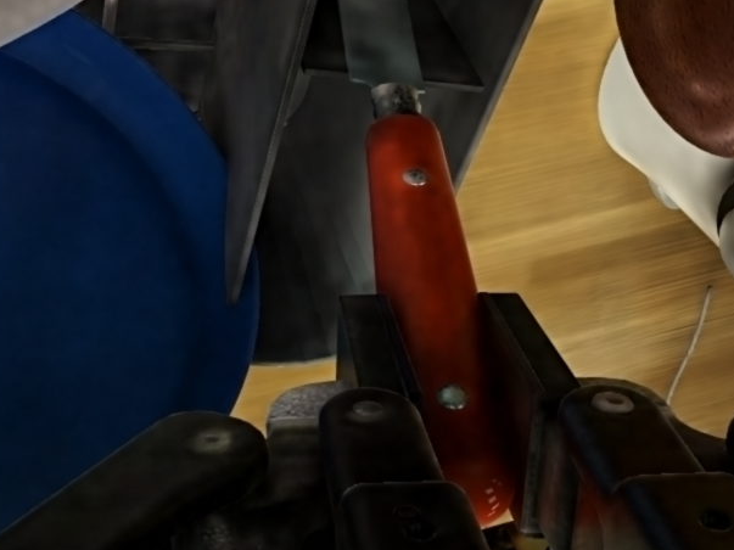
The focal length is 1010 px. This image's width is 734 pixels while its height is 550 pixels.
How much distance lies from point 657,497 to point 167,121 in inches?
9.41

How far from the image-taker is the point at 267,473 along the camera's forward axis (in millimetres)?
115

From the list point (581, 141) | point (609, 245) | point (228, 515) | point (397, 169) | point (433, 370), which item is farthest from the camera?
point (609, 245)

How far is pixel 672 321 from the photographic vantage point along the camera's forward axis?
26.29 inches

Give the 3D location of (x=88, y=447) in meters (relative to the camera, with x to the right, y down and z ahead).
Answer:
(-0.072, 0.044, 0.256)

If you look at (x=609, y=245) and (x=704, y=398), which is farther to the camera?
(x=704, y=398)

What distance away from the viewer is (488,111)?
25.3cm

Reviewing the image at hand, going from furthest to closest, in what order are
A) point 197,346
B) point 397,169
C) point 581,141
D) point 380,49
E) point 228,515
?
point 581,141 > point 197,346 > point 380,49 > point 397,169 > point 228,515

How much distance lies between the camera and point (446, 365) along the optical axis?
0.149m

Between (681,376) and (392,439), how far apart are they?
0.654 m

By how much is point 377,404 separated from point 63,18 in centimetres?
22.6

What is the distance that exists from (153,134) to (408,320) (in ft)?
0.585

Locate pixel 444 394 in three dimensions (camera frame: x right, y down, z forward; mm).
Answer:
(11, 17, 144)

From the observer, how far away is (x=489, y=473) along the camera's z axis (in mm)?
137

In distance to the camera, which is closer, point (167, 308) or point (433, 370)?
point (433, 370)

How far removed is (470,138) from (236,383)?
0.288ft

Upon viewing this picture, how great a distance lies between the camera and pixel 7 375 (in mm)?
255

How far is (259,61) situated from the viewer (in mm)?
265

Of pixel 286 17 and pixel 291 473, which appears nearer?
pixel 291 473

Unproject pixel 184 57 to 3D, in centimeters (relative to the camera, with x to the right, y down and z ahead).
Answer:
(-6.7, -7.9, 36.6)

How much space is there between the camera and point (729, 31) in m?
0.186

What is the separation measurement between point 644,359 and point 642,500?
2.026 feet

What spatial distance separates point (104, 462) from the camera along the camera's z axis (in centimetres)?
10.5
